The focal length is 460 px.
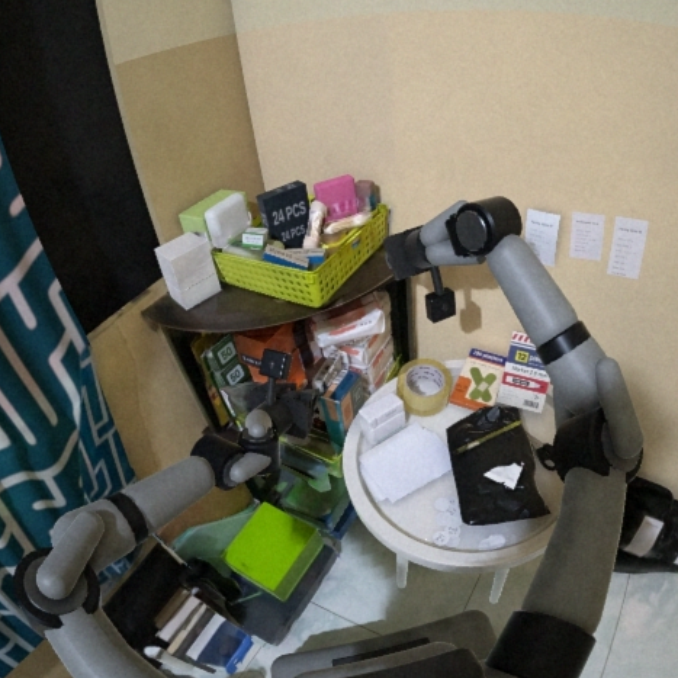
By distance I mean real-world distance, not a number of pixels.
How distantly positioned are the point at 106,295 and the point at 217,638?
770 mm

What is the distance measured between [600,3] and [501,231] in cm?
37.6

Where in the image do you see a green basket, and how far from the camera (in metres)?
(311, 286), 0.708 metres

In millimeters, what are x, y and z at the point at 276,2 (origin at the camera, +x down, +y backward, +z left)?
(-615, -678, 128)

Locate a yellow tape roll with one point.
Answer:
(434,369)

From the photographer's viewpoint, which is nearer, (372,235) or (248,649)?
(372,235)

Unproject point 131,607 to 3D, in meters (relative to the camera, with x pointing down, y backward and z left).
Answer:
(0.591, -0.815, 0.455)

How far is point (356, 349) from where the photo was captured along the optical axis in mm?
864

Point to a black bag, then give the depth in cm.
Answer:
[511,449], 72.2 cm

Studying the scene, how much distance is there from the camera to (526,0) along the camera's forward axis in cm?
48.0

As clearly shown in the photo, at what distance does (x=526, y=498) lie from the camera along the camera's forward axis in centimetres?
65.9

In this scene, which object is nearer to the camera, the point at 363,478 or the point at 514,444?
the point at 514,444

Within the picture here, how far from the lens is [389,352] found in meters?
0.962

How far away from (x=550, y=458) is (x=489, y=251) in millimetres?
460

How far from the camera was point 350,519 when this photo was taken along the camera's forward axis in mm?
1153

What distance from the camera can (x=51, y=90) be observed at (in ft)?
1.746

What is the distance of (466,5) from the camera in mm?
529

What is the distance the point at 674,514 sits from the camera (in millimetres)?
856

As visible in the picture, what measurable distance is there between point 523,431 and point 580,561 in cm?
43.6

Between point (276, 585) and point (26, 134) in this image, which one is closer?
point (26, 134)
